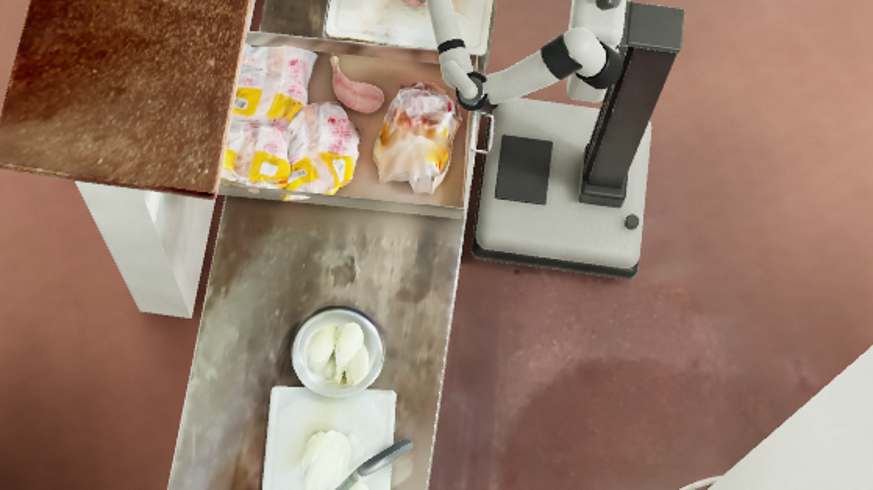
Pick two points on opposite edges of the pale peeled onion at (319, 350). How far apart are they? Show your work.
Actual size ≈ 11.7 cm
Endpoints: (312, 372), (328, 324)
Size in pixels = √((328 − 312)² + (372 − 324)²) = 51 px
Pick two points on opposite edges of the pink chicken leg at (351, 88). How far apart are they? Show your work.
Actual size ≈ 13.8 cm
Endpoints: (334, 75), (377, 108)
Size in pixels = √((377 − 334)² + (108 − 75)²) = 54 px
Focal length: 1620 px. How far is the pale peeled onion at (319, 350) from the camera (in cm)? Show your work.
Distance = focal length × actual size ÷ size in pixels = 1620 × 11.7 ÷ 51 = 371.6 cm
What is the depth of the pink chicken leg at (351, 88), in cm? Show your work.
Distance = focal length × actual size ÷ size in pixels = 1620 × 13.8 ÷ 54 = 414.0 cm
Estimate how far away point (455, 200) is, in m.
3.915
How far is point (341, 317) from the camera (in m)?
3.781
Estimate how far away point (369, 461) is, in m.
3.654
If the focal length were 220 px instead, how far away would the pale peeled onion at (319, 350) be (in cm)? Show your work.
Distance = focal length × actual size ÷ size in pixels = 220 × 11.7 ÷ 51 = 50.5 cm
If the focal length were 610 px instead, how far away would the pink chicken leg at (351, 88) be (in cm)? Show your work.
Distance = focal length × actual size ÷ size in pixels = 610 × 13.8 ÷ 54 = 155.9 cm
